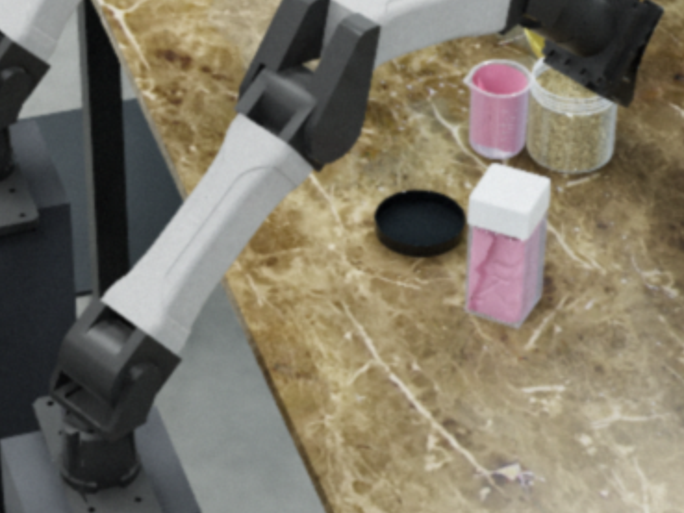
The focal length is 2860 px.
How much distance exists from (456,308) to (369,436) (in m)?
0.191

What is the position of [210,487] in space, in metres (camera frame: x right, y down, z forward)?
(-0.160, 0.282, 3.490)

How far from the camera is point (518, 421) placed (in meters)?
2.490

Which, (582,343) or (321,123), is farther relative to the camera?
(582,343)

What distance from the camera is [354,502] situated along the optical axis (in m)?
2.409

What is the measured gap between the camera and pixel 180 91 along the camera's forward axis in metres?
2.867

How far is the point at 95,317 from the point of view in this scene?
2.359 m

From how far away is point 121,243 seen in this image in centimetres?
353.8

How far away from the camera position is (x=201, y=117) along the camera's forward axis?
2833 mm

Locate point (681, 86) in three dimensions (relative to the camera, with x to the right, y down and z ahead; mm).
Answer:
(344, -173, 2886)

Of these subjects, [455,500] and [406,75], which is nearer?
[455,500]

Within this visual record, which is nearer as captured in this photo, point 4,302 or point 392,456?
point 392,456

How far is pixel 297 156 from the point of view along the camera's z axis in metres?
2.364

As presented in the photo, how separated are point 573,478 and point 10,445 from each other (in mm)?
484

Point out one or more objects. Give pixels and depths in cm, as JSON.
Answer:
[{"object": "pink measuring cup", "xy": [505, 104], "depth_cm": 273.6}, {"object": "pink airtight container", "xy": [519, 286], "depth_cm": 255.3}]

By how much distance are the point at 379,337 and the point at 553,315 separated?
0.163m

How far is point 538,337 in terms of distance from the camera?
2578mm

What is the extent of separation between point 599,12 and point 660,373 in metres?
0.338
